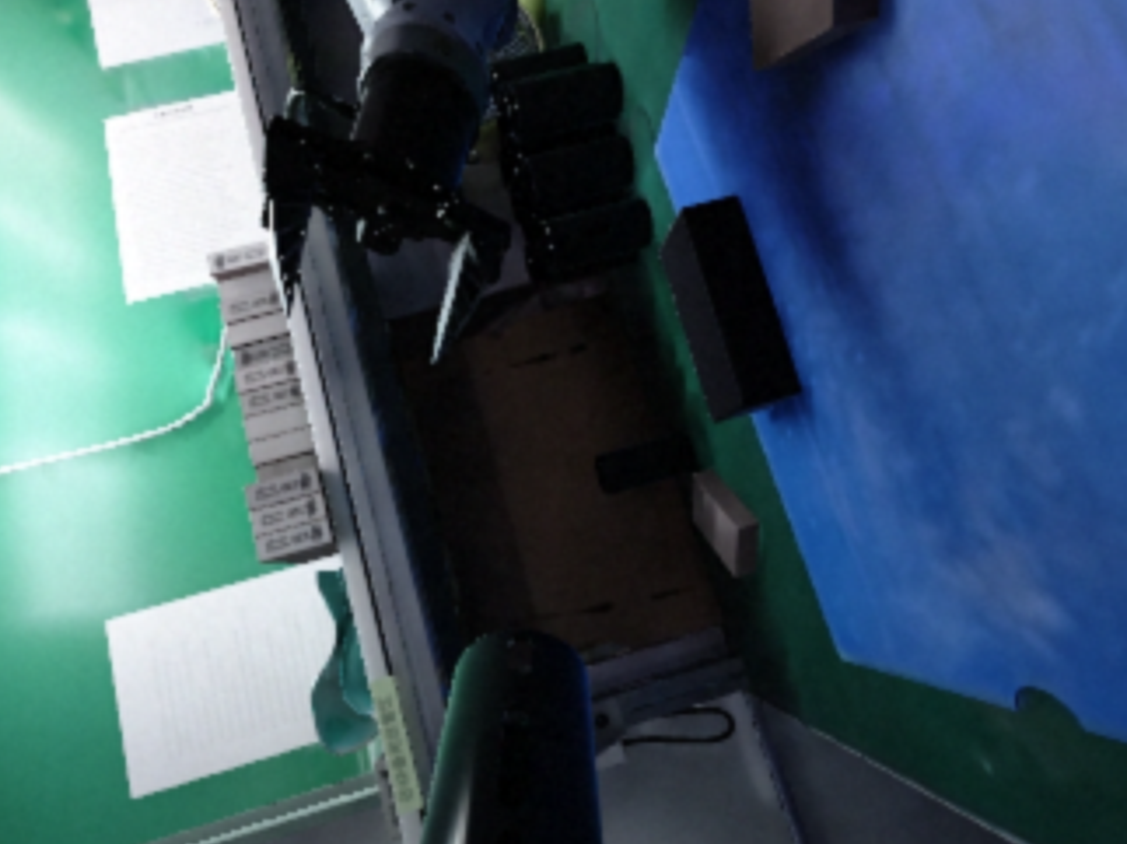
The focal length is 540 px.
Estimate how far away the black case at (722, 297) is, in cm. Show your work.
Real size ≈ 16.1 cm
Opposite edges: (693, 203), (759, 413)
Apparent size = sqrt((759 - 693)^2 + (413 - 203)^2) = 220 px
Depth = focal length * real size / apparent size = 540 * 16.1 / 220 = 39.5 cm
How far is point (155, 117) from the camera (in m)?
0.80
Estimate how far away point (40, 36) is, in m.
0.82
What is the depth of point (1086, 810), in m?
0.26
